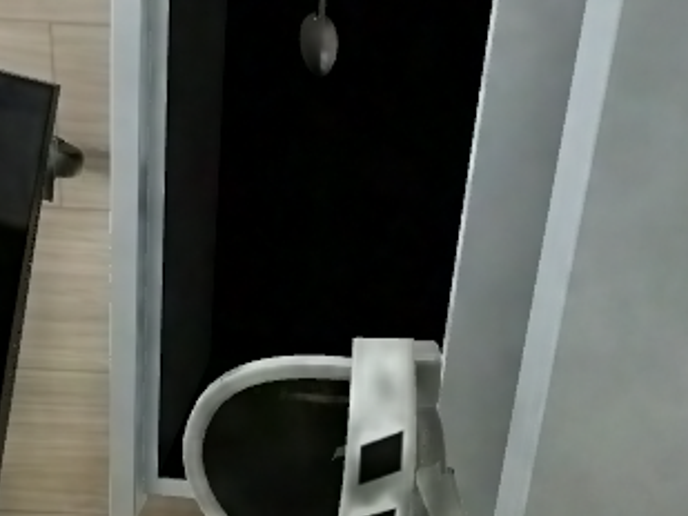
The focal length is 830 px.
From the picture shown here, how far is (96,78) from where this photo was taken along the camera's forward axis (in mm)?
814

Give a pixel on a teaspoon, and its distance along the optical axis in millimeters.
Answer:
[323, 56], 642 millimeters

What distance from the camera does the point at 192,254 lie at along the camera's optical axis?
1.923 ft

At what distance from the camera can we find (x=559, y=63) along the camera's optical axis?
16.57 inches

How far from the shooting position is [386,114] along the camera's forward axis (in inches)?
26.01

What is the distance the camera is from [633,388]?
0.240m

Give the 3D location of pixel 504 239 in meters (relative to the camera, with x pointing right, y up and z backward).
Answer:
(0.085, 0.009, -0.443)

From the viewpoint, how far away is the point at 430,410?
0.139 metres

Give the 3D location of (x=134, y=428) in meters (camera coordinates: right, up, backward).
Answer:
(-0.127, -0.104, -0.500)

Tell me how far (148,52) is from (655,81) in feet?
1.005

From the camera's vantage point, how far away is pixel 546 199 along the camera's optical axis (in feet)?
1.436

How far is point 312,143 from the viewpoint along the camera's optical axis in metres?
0.668
